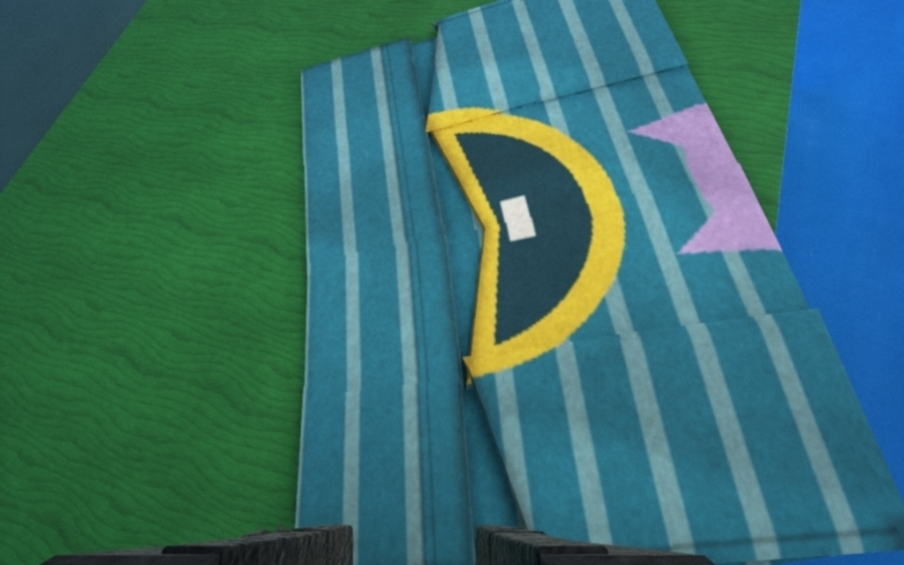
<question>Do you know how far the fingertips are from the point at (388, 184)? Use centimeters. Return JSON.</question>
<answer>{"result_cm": 17.8}</answer>
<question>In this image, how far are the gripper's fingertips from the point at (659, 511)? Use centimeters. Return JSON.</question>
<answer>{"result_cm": 9.2}</answer>
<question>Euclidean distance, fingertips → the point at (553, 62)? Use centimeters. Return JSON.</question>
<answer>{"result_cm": 24.3}</answer>
